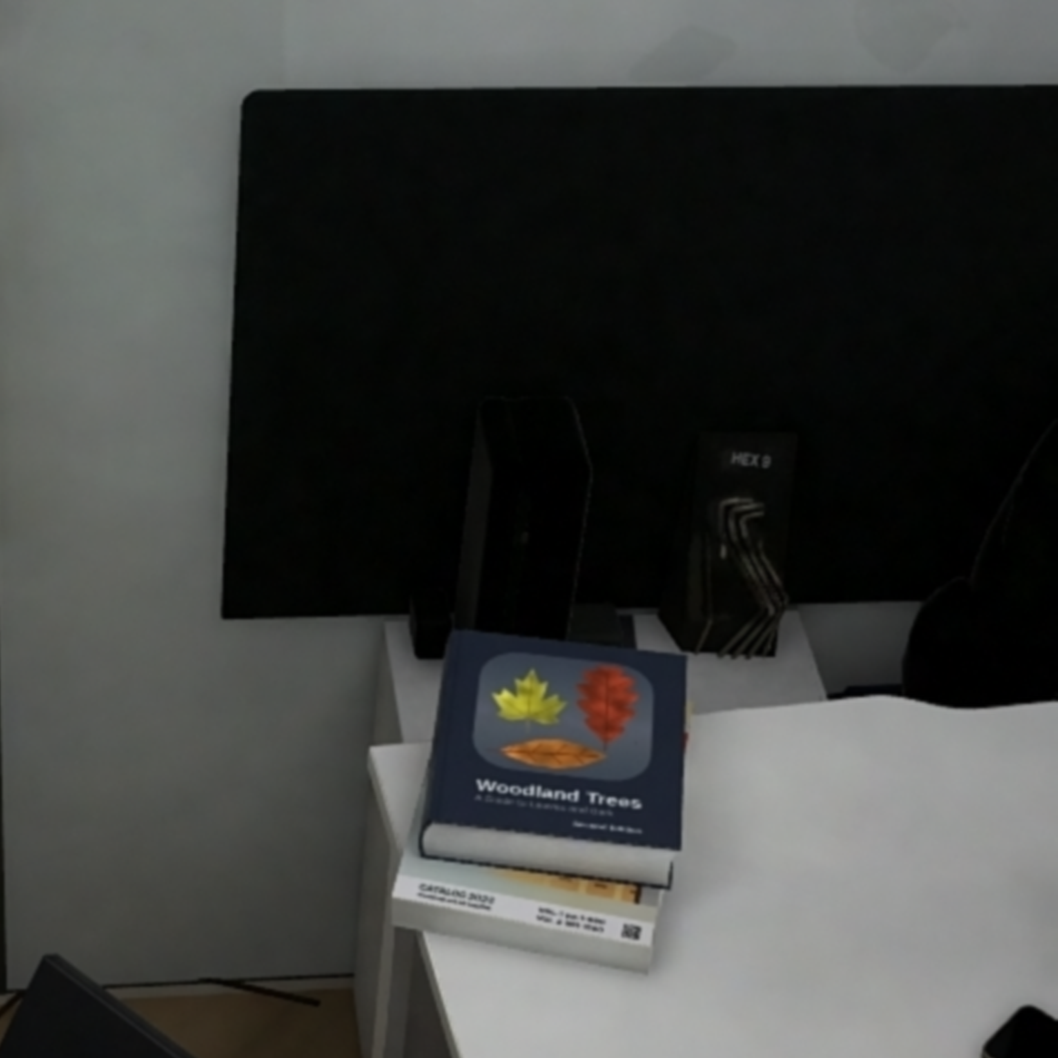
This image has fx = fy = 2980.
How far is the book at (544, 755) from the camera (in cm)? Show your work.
Actual size ≈ 20.8 cm
Opposite edges: (432, 741), (683, 773)
Apparent size = sqrt((683 - 432)^2 + (773 - 741)^2) = 253 px
Depth = focal length * actual size / apparent size = 2980 * 20.8 / 253 = 245.0 cm
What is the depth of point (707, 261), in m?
2.749
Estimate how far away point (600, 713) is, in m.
2.511
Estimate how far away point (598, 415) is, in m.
2.845
